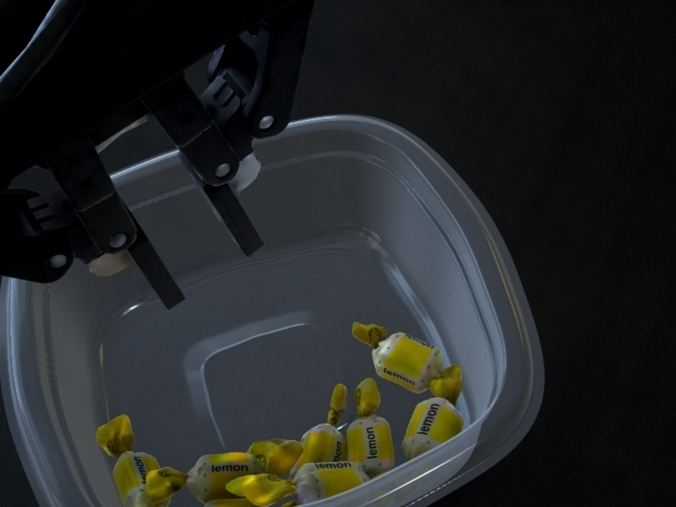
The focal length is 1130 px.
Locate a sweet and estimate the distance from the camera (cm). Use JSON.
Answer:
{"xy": [398, 351], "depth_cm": 41.5}

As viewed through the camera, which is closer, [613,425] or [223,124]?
[223,124]

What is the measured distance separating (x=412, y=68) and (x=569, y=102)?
0.076 m

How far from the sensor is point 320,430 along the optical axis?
1.295 feet

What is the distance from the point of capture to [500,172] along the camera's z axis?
48.6 centimetres

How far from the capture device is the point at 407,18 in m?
0.554

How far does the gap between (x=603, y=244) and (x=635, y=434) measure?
0.087 metres

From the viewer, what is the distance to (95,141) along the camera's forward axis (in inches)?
11.38

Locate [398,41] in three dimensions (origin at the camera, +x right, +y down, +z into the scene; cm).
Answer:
(2.9, -10.2, 54.4)

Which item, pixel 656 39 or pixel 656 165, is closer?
pixel 656 165

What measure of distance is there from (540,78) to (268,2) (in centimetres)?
36.7

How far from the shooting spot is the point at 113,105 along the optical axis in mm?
166

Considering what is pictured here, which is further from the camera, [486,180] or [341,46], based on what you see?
[341,46]

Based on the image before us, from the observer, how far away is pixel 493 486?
0.396m

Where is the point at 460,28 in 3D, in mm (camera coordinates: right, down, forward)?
(59, -109, 546)

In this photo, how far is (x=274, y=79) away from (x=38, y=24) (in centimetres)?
15.1

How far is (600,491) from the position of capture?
0.391 metres

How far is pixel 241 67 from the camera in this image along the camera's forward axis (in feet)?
1.055
